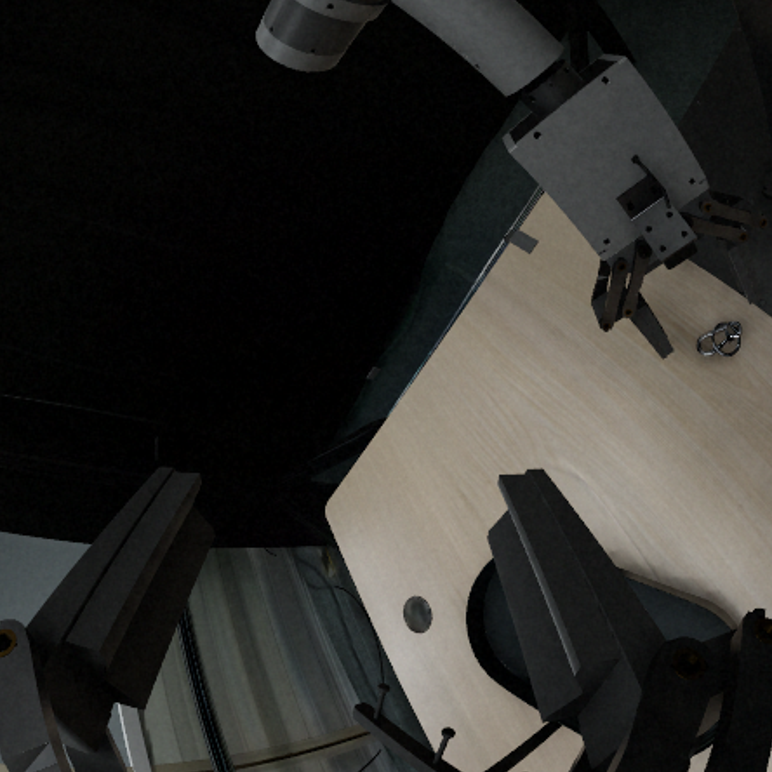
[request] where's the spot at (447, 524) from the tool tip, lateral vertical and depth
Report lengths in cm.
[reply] 9.7 cm to the right / 26.2 cm down / 29.8 cm forward.
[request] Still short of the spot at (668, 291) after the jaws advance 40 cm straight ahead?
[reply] No.
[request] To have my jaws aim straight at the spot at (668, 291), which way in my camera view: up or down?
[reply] Up.
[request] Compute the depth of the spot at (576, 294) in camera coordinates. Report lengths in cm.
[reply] 41.0 cm.
